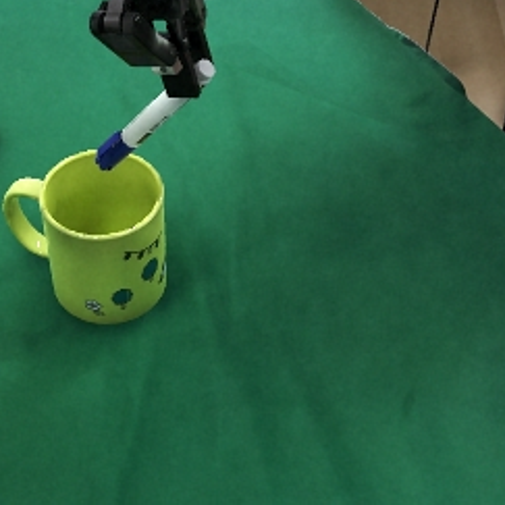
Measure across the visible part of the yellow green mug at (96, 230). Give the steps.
True span ≈ 12.3 cm
Edge pixels: (65, 160), (135, 317)
Span in the image = √((135 - 65)² + (317 - 160)²) = 172 px
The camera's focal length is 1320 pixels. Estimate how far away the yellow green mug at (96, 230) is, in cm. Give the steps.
Distance = focal length · true span / span in the image = 1320 · 12.3 / 172 = 94.4 cm
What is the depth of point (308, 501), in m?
0.852
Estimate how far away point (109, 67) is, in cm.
114.1
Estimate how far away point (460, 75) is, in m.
2.259
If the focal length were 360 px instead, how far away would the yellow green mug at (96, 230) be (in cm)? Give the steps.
Distance = focal length · true span / span in the image = 360 · 12.3 / 172 = 25.7 cm
